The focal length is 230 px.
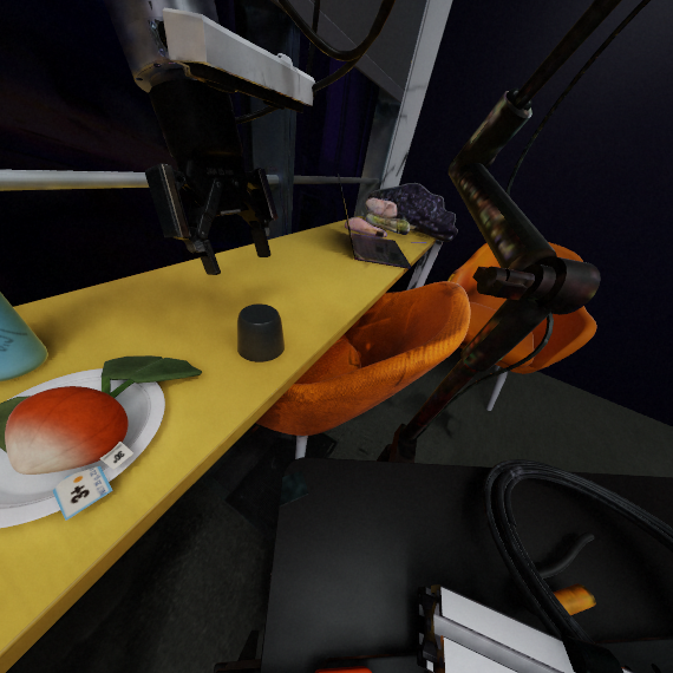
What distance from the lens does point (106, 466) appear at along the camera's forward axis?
0.666 ft

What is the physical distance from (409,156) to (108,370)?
187.5 centimetres

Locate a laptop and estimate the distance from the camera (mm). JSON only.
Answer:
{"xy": [366, 243], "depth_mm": 954}

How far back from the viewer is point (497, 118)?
0.240 metres

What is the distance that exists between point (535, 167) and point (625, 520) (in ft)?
5.476

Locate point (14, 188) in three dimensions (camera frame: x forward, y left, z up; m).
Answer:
(0.372, 0.542, 0.243)

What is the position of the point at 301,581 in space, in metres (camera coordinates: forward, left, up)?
(0.176, 0.031, -0.207)

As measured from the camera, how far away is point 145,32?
0.618 feet

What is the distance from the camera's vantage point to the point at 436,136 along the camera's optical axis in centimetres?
146.4

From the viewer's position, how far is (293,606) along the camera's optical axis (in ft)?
0.540

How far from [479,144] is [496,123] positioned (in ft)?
0.060

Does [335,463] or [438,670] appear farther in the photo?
[335,463]

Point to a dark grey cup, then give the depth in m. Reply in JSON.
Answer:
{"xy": [262, 345], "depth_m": 0.348}

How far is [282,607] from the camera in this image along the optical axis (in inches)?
6.41

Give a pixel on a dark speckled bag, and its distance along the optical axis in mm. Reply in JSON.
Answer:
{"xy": [423, 214], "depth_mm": 1179}

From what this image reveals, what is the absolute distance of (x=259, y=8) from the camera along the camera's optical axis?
683mm

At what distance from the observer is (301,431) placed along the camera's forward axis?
61.7 centimetres

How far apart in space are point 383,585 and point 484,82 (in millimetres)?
1962

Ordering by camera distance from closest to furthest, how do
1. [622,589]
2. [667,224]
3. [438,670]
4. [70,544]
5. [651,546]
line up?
1. [438,670]
2. [70,544]
3. [622,589]
4. [651,546]
5. [667,224]

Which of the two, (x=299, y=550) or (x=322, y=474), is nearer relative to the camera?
(x=299, y=550)
